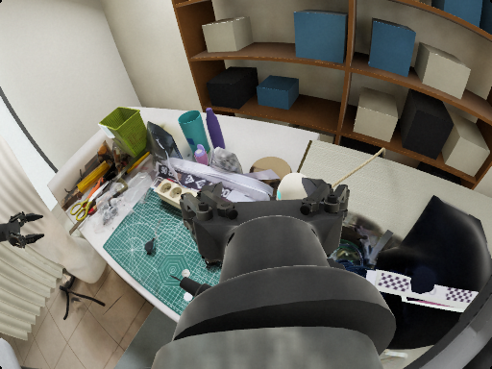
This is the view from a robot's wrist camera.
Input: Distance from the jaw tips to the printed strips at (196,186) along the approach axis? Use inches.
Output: ~13.2 inches
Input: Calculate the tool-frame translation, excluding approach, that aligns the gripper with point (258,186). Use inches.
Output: 0.3 inches right, then 4.0 inches down
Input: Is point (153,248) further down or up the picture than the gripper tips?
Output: Down
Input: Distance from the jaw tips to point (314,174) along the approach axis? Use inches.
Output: ~13.2 inches
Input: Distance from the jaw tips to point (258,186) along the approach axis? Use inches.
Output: ~11.5 inches
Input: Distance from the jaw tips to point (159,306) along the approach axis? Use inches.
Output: ~3.2 inches
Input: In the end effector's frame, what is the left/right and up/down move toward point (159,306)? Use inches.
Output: 9.0 inches left, then 13.4 inches down
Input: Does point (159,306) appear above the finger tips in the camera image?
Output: No
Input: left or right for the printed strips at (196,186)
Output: Left
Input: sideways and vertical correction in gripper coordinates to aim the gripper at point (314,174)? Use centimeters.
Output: 16.6 centimeters right, then 7.6 centimeters down
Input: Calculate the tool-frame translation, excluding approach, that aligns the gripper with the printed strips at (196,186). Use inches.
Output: 6.7 inches left, then 4.6 inches down
